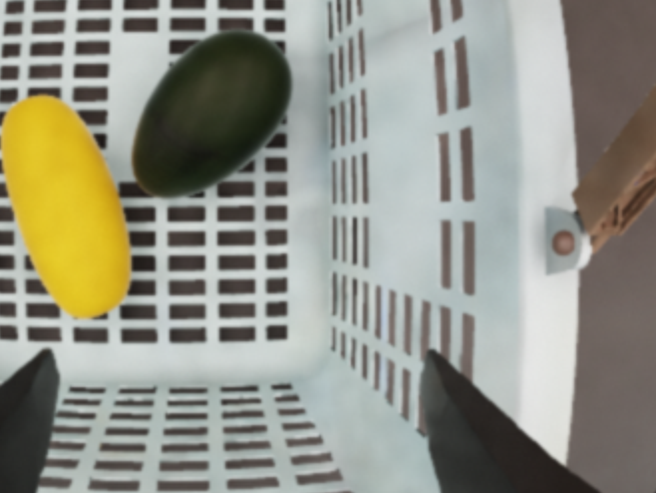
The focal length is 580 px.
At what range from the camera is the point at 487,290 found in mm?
178

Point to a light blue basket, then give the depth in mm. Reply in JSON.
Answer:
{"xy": [511, 314], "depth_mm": 166}

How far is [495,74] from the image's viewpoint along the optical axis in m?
0.167

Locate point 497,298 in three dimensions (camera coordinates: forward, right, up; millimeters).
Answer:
(173, 52, -16)

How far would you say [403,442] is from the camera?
0.773 ft

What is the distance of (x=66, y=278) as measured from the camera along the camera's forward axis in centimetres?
26.1

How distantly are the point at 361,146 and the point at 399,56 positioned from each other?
2.26 inches

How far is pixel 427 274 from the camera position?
0.714ft

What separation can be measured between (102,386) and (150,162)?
0.435 ft

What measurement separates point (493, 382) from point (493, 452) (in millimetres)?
89

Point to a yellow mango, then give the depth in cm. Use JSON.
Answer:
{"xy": [58, 226], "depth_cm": 25.6}

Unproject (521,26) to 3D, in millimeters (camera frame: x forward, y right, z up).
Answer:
(156, 58, 62)

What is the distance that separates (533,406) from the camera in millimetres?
162

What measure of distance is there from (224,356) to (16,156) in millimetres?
162

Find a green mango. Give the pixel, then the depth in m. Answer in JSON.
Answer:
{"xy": [204, 96], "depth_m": 0.258}

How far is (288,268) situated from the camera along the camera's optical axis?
1.109 feet

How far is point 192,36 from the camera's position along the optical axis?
1.045ft
